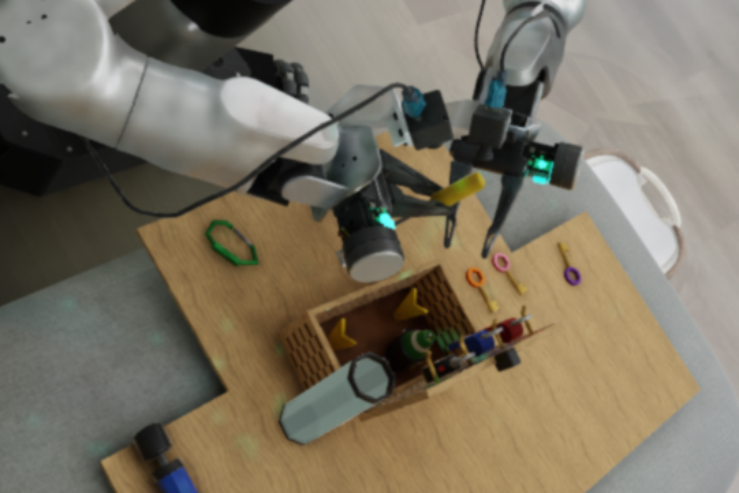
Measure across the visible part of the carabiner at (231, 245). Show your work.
True size: about 5.3 cm
Edge pixels: (209, 225), (251, 264)
Apparent size = sqrt((251 - 209)^2 + (264 - 225)^2) = 57 px
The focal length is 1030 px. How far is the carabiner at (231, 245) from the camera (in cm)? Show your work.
Distance = focal length * true size / apparent size = 1030 * 5.3 / 57 = 95.8 cm
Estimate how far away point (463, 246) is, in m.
1.12
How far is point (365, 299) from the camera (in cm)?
97.8
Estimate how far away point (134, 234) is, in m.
1.36
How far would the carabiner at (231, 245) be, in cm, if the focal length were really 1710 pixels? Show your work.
Distance = focal length * true size / apparent size = 1710 * 5.3 / 57 = 159.0 cm
